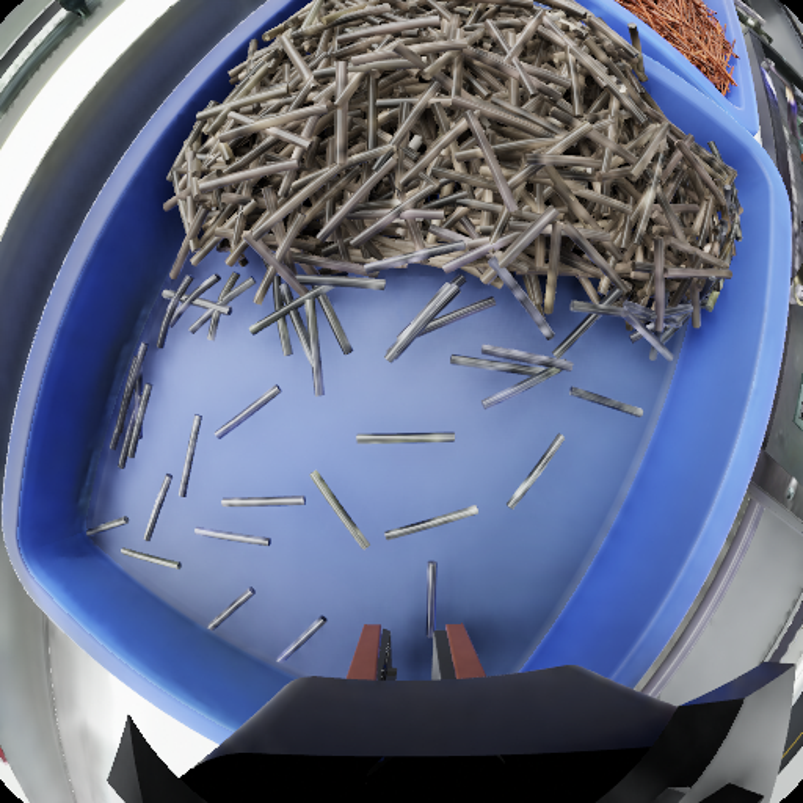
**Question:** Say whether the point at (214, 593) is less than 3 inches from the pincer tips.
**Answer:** Yes.

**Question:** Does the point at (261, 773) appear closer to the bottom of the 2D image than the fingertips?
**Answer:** Yes.

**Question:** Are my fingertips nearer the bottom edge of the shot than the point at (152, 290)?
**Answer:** Yes.

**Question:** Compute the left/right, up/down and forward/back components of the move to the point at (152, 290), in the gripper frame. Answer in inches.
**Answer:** Left: 3.0 inches, up: 3.9 inches, forward: 0.4 inches.

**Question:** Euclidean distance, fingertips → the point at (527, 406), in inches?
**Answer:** About 2.9 inches.

